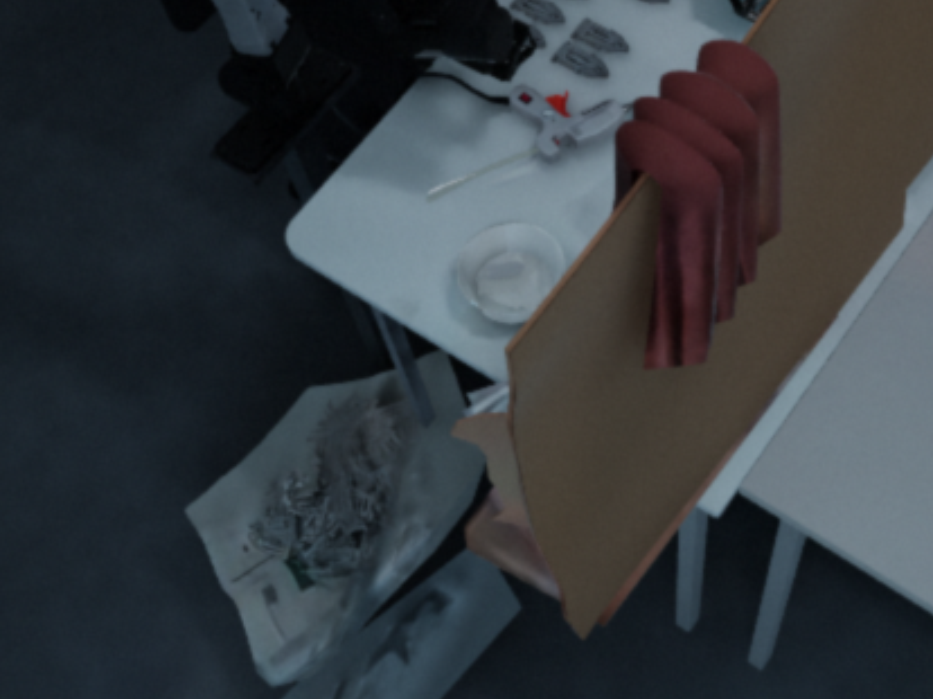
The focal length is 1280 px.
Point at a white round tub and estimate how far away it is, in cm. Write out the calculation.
Pixel: (496, 244)
Edges: (478, 306), (540, 227)
Apparent size = √((540 − 478)² + (306 − 227)²) = 100 px
True size ≈ 11.4 cm
Distance from the camera = focal length × true size ÷ apparent size = 1280 × 11.4 ÷ 100 = 145.9 cm
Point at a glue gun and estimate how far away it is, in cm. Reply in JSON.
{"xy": [553, 134], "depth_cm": 154.0}
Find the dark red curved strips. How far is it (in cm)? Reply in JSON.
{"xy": [713, 210], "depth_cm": 81.0}
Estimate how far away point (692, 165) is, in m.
0.790
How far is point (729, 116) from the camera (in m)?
0.806
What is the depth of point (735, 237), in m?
0.874
